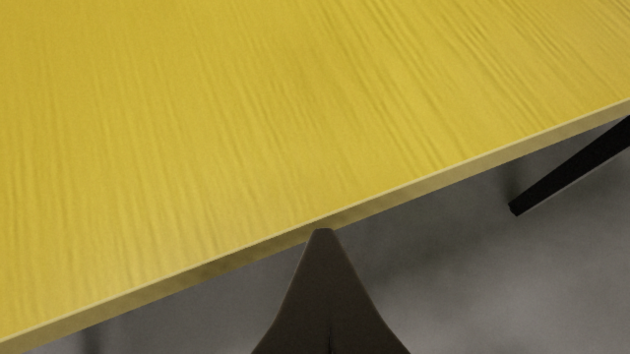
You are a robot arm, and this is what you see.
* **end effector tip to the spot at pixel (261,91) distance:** 9.8 centimeters
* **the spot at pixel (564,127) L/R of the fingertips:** right
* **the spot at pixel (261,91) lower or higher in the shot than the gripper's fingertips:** higher
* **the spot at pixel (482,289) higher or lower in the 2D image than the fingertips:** lower
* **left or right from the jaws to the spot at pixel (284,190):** left
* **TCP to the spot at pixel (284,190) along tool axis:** 5.2 centimeters
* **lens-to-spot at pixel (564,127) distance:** 16.2 centimeters
